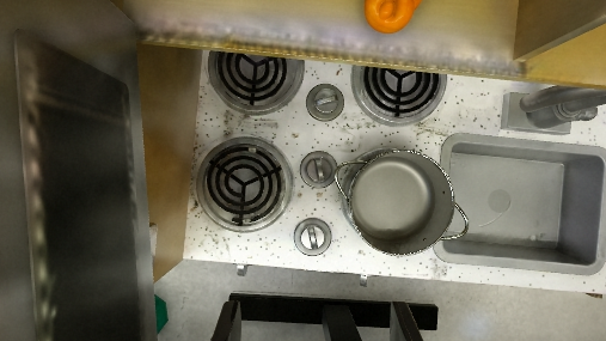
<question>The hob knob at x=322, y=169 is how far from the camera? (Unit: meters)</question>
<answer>~0.516 meters</answer>
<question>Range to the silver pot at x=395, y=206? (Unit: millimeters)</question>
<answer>~521 millimeters</answer>
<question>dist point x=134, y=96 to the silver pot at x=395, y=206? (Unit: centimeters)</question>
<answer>~36.6 centimeters</answer>
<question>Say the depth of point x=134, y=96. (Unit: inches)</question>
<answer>~10.7 inches</answer>
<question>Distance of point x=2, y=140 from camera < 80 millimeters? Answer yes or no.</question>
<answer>no</answer>
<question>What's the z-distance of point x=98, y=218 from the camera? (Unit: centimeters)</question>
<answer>~20.9 centimeters</answer>
